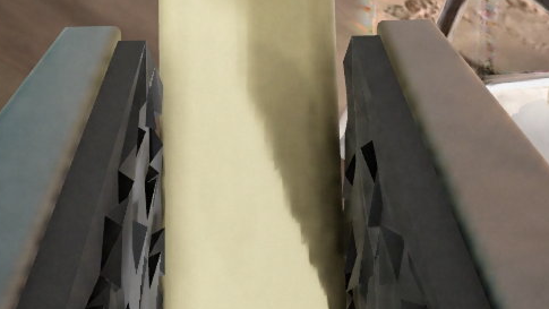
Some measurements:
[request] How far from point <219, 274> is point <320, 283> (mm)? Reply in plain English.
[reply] distance from point <320, 283> to point <219, 274> is roughly 7 mm
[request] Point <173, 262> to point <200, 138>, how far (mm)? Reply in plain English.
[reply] distance from point <173, 262> to point <200, 138> is roughly 9 mm
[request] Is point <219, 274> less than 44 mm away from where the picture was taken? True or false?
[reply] False
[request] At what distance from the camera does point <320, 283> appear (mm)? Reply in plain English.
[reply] From the lens, point <320, 283> is about 87 mm away.
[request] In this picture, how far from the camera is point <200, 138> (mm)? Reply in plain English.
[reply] The distance from the camera to point <200, 138> is 89 mm.
